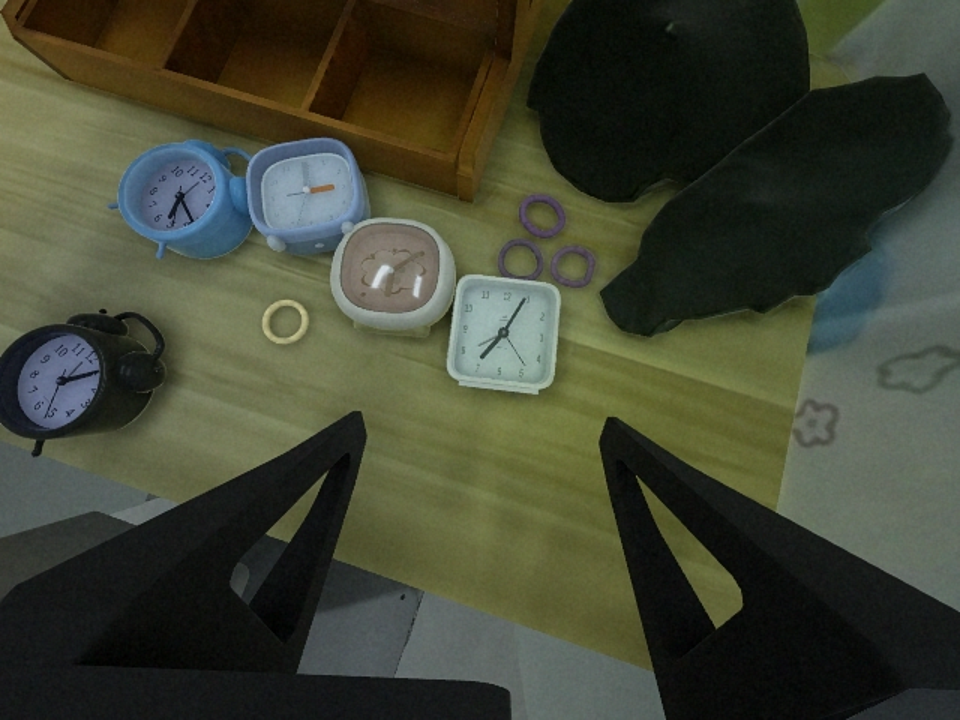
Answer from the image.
Considering the white square alarm clock at (494, 324) and the black round alarm clock at (74, 383), the one nearest the gripper tips turns out to be the white square alarm clock.
The Euclidean distance from the gripper fingertips to the light blue round alarm clock at (183, 176) is 13.0 inches.
To grasp the light blue square alarm clock at (314, 171), the jaws have to slide left.
To be in line with the black cloth at (878, 153), the fingertips should slide 11.7 inches to the right.
I need to move sideways to line up with the purple ring at (507, 246), and the move is 0.8 inches to the right.
